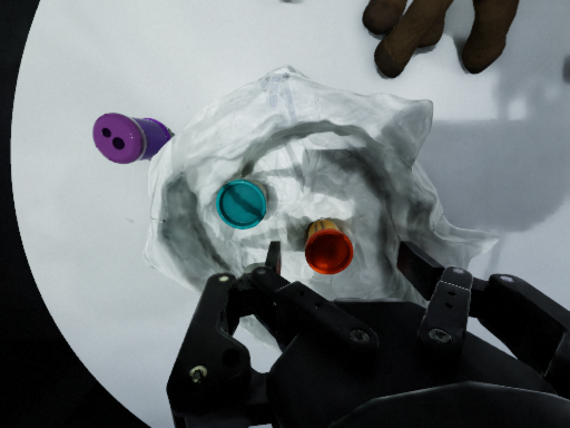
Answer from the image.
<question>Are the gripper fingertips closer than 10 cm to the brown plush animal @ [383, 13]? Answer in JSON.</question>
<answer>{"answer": false}</answer>
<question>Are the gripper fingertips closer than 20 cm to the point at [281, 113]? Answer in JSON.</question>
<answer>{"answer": true}</answer>
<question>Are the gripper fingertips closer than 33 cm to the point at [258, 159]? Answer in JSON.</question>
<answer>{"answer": true}</answer>
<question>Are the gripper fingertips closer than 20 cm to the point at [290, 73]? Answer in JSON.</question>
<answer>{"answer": true}</answer>
